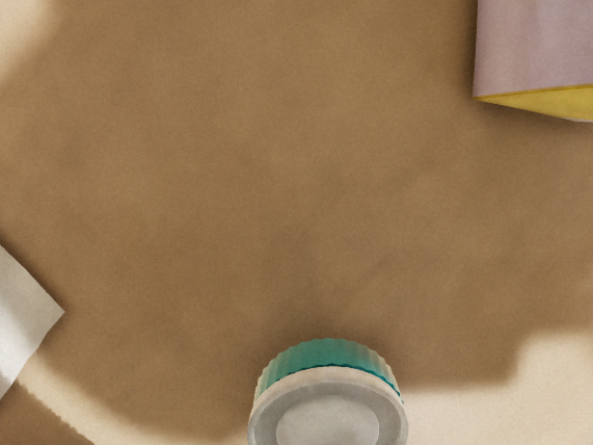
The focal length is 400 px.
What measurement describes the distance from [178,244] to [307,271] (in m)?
0.032

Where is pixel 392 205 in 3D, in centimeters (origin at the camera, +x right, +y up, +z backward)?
(2.2, 0.4, -9.3)

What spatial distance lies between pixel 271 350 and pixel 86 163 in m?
0.068

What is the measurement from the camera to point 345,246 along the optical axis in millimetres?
95

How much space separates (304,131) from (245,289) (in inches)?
1.60

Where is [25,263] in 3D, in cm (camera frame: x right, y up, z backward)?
(-7.8, -1.2, -9.8)

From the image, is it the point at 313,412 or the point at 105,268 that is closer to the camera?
the point at 313,412

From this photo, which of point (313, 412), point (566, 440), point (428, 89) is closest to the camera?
point (313, 412)

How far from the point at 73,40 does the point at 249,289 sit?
0.078 meters

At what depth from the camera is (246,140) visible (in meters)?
0.090

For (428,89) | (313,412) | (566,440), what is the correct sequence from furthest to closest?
(566,440) → (428,89) → (313,412)

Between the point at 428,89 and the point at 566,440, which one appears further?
the point at 566,440

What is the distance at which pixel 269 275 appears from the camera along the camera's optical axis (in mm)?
97

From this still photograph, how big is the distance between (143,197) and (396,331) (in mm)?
72

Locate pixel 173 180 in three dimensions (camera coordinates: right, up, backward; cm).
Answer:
(-2.9, 1.0, -9.2)

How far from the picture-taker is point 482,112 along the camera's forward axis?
0.087 meters

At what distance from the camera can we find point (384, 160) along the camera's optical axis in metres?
0.090

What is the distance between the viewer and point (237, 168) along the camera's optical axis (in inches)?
3.60

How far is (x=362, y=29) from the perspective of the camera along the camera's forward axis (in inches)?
3.28

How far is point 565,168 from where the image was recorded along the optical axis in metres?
0.089

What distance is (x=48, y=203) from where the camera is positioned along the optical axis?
9.4cm

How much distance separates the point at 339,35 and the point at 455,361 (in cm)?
9.0

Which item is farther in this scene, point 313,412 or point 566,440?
point 566,440
